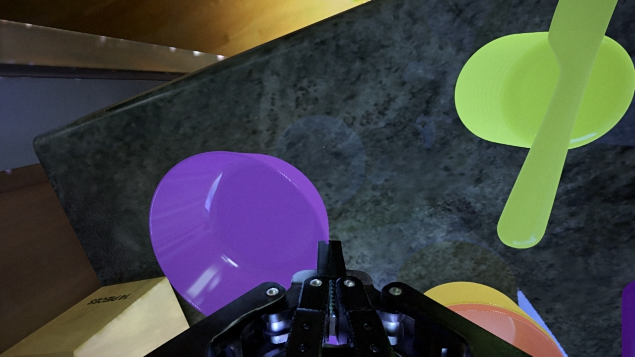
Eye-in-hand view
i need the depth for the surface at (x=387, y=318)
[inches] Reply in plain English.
The camera is separated from the surface at (x=387, y=318) by 5.0 in.

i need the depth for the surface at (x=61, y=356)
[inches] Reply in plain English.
The camera is separated from the surface at (x=61, y=356) by 10.1 in.

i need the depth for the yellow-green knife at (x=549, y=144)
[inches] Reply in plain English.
The camera is separated from the yellow-green knife at (x=549, y=144) by 6.0 in.

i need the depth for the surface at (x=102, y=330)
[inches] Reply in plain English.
The camera is separated from the surface at (x=102, y=330) by 10.9 in.

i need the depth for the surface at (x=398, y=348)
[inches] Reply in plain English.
The camera is separated from the surface at (x=398, y=348) by 5.1 in.

